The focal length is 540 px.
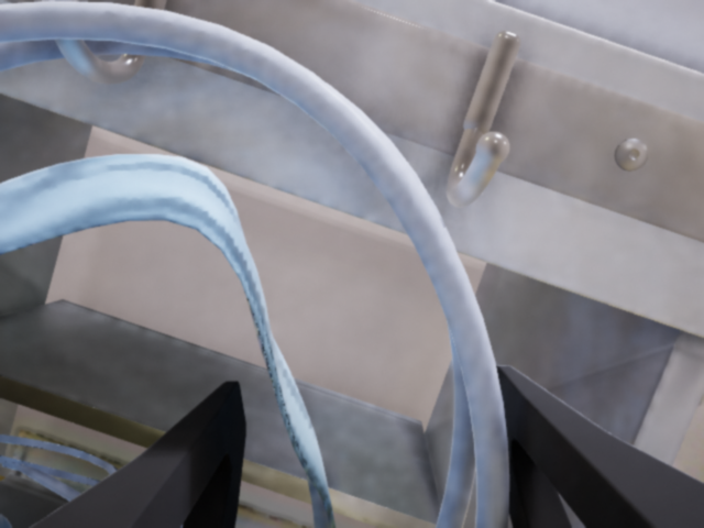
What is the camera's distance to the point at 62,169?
0.116 meters

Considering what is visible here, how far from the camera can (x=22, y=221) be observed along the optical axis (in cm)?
9.6

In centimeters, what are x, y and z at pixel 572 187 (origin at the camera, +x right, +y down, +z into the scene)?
(5.4, -1.9, 13.1)

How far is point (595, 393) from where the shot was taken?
0.175 m

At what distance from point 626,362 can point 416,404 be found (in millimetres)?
301

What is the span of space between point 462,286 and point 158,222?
1.310 ft

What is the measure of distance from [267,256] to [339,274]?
61 millimetres

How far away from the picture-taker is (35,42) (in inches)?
4.27

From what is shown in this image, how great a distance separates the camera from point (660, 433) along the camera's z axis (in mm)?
145

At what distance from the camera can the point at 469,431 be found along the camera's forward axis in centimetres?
11.4

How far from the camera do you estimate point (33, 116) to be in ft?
1.058

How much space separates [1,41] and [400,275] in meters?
0.362

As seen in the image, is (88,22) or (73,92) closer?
(88,22)

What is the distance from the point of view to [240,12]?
0.130 meters

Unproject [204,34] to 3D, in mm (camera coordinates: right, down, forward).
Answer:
(-24, -37, 86)

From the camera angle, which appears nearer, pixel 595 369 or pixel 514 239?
pixel 514 239

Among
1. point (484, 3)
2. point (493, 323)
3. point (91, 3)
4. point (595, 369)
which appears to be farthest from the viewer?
point (493, 323)
